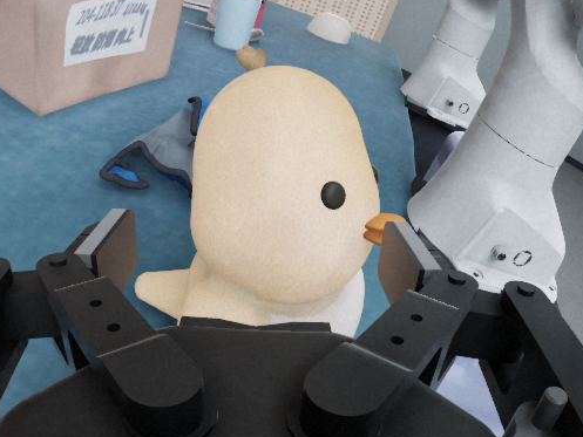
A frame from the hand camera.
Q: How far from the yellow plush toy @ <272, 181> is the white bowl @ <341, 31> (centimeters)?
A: Roughly 103.6cm
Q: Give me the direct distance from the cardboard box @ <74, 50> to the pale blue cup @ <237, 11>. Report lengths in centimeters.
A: Roughly 37.6cm
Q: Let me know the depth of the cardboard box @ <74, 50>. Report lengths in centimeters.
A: Roughly 40.6cm
